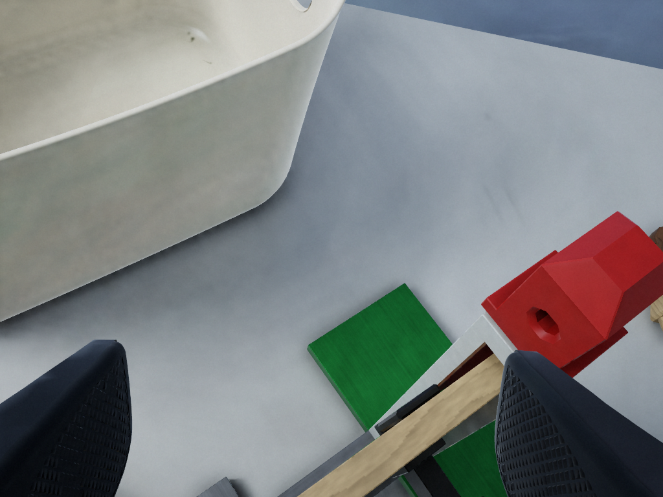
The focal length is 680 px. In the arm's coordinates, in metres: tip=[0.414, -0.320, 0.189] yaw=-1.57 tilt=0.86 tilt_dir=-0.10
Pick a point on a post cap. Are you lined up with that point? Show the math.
Post cap: at (584, 285)
Going straight down, the gripper lands: below the image
Gap right in the image ≈ 0.062 m
Gap up in the image ≈ 0.029 m
Image right, in the arm's axes = (cos(yaw), sin(yaw)) = (cos(-1.57), sin(-1.57)) = (0.001, -1.000)
Image up, in the arm's axes = (-sin(yaw), cos(yaw)) = (1.000, 0.001)
Move = gap right × image right + gap up × image up = 0.062 × (0.001, -1.000) + 0.029 × (1.000, 0.001) = (0.029, -0.062) m
New position = tip + move = (0.414, -0.320) + (0.029, -0.062) = (0.443, -0.382) m
Distance to move = √(0.029² + (-0.062)²) = 0.068 m
Lined up (within 0.02 m)? 0.068 ≥ 0.02, so no
